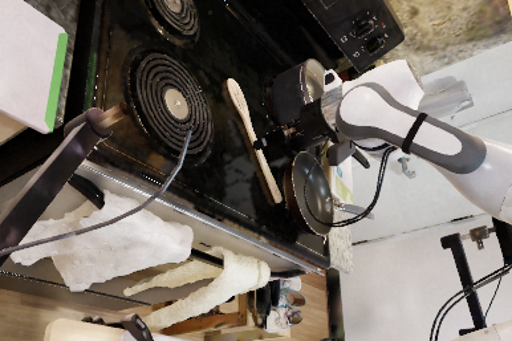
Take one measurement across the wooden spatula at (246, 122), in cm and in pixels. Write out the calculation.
Physical span ≈ 29.6 cm
Opposite edges: (230, 78), (277, 202)
Apparent span = sqrt((277 - 230)^2 + (202 - 78)^2) = 133 px
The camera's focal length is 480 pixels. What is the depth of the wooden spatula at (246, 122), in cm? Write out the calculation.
Depth = focal length * physical span / apparent span = 480 * 29.6 / 133 = 106.8 cm
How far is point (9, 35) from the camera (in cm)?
69.9
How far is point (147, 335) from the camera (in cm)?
84.3
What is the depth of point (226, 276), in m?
1.014
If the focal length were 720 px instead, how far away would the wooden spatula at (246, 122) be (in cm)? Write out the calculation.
Depth = focal length * physical span / apparent span = 720 * 29.6 / 133 = 160.2 cm
